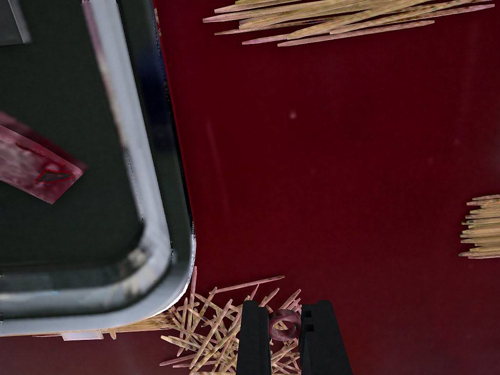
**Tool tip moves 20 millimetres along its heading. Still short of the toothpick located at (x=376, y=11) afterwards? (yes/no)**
yes

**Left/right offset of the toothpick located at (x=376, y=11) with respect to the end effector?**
right 24 millimetres

